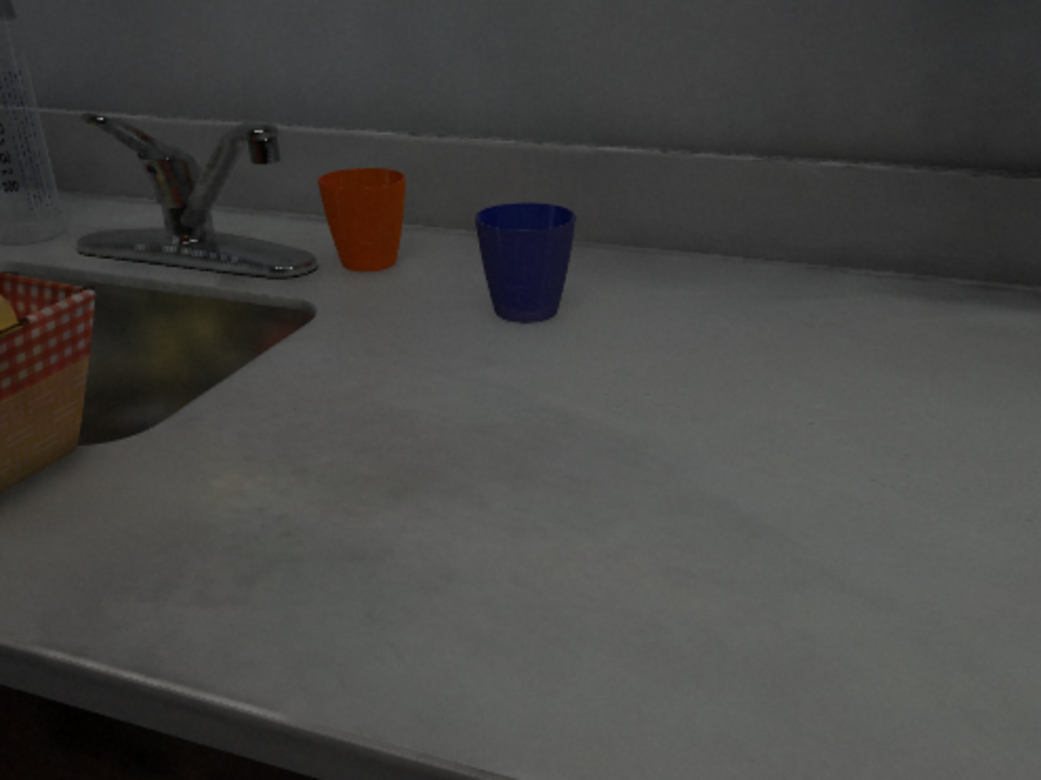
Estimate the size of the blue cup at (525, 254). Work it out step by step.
Actual size ≈ 10.2 cm
Edge pixels: (525, 201), (525, 323)
Apparent size = 323 − 201 = 122 px
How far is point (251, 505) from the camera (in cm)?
51.1
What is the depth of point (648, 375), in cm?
65.5
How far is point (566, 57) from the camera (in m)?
0.861
